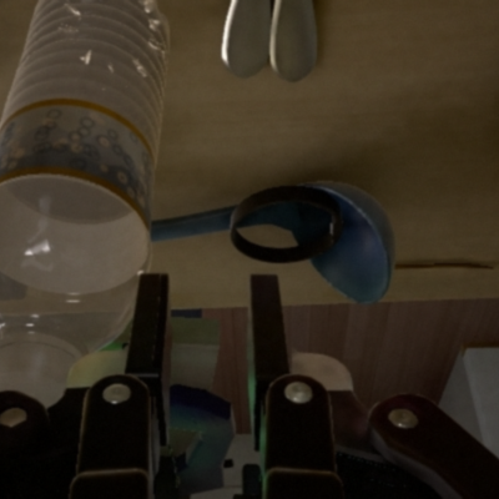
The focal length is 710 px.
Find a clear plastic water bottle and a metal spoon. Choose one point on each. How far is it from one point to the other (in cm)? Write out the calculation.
Clear plastic water bottle: at (45, 185), depth ≈ 21.9 cm
Metal spoon: at (245, 40), depth ≈ 34.0 cm
Gap in the image plane ≈ 10.5 cm
Depth gap = 34.0 − 21.9 = 12.1 cm
Total distance = √(gap in the image plane² + depth gap²) = √(10.5² + 12.1²) = 16.0 cm
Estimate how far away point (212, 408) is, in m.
0.710
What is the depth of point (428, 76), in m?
0.361
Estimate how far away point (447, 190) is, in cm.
42.2
